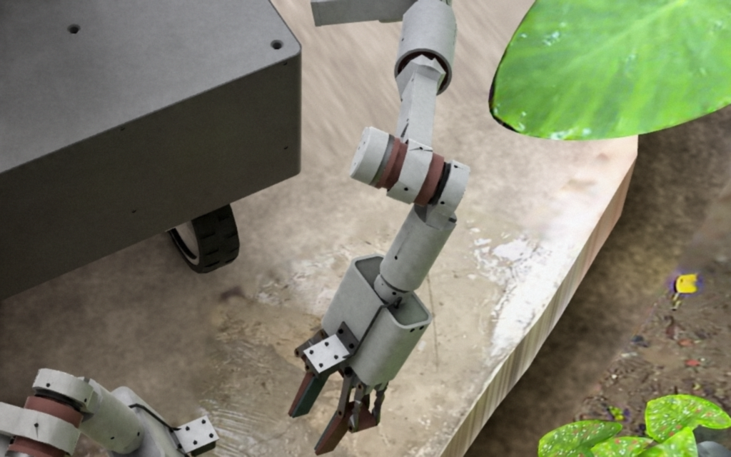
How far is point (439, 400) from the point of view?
183.4cm

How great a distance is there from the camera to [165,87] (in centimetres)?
157.3

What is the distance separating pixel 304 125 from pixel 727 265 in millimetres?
559

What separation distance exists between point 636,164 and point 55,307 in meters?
0.80

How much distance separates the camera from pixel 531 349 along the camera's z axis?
195.3 cm

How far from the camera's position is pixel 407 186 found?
54.13 inches

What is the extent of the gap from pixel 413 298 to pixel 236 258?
488mm

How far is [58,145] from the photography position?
153.0 centimetres

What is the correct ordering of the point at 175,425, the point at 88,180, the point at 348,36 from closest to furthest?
the point at 88,180
the point at 175,425
the point at 348,36

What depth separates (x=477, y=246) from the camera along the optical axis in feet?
6.41

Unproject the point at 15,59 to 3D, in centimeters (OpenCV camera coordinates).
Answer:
(-33.3, -16.0, 158.7)

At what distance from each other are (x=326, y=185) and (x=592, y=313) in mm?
363

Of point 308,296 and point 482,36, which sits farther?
point 482,36

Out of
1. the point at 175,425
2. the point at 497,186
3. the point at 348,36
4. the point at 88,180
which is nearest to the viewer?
the point at 88,180

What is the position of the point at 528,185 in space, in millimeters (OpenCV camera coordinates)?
(196, -52, 2007)

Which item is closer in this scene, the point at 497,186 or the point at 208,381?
the point at 208,381

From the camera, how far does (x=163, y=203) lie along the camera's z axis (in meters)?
1.67

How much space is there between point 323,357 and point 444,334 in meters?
0.41

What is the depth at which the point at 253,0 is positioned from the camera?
5.380ft

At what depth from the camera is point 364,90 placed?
6.835ft

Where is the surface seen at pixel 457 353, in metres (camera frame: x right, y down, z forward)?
(0.103, 0.140, 1.869)

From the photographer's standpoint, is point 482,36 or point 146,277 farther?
point 482,36

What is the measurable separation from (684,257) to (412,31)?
70.6 cm
